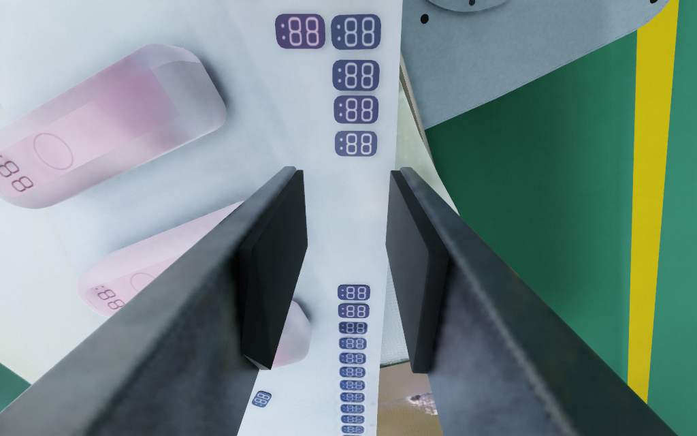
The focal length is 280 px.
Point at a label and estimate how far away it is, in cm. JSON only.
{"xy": [344, 78], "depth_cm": 10.7}
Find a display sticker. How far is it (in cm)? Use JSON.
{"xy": [359, 26], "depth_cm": 10.0}
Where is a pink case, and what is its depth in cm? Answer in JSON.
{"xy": [40, 161], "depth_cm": 10.0}
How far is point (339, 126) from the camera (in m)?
0.116
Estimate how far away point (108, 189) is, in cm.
13.1
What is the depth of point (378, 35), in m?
0.101
